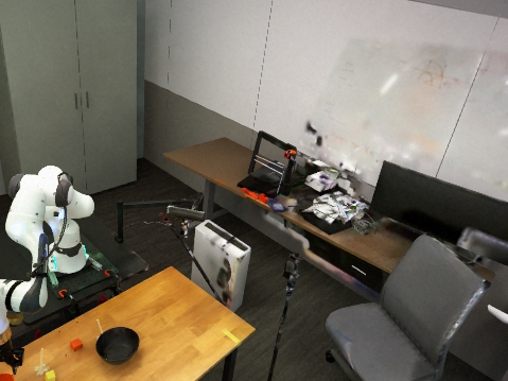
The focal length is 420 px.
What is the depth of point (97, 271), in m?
2.066
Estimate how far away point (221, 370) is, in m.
2.605
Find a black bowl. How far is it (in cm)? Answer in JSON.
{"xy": [109, 349], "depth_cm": 175.1}
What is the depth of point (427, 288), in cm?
219.6
